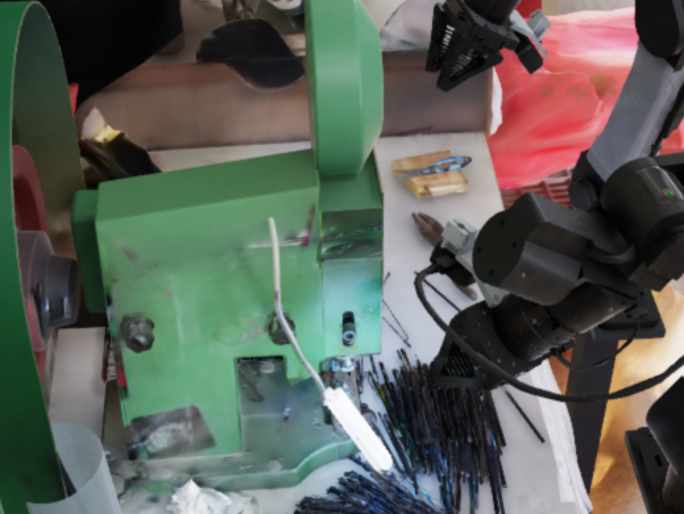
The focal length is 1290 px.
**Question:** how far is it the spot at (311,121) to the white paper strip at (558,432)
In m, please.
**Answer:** Around 0.45 m, point to point.

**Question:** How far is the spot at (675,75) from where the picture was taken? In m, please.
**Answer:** 1.25 m from the camera.

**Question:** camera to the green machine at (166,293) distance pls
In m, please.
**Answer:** Approximately 1.12 m.

